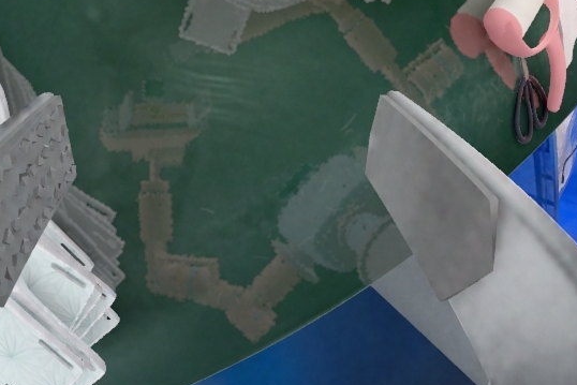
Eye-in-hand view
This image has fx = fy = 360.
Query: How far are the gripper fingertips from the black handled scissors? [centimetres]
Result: The Euclidean distance from the gripper fingertips to the black handled scissors is 42 cm.
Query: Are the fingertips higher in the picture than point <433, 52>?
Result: No.
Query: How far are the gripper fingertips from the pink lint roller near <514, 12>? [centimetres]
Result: The Euclidean distance from the gripper fingertips to the pink lint roller is 34 cm.
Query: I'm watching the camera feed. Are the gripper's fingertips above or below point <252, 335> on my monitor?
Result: In the photo, the gripper's fingertips are above point <252, 335>.
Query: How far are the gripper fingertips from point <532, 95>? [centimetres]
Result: The Euclidean distance from the gripper fingertips to point <532, 95> is 43 cm.
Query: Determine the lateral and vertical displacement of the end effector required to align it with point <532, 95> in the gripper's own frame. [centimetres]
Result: The in-plane displacement from the gripper axis to point <532, 95> amounts to 37 cm to the right and 5 cm down.
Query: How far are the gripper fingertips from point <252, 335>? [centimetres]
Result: The Euclidean distance from the gripper fingertips to point <252, 335> is 26 cm.
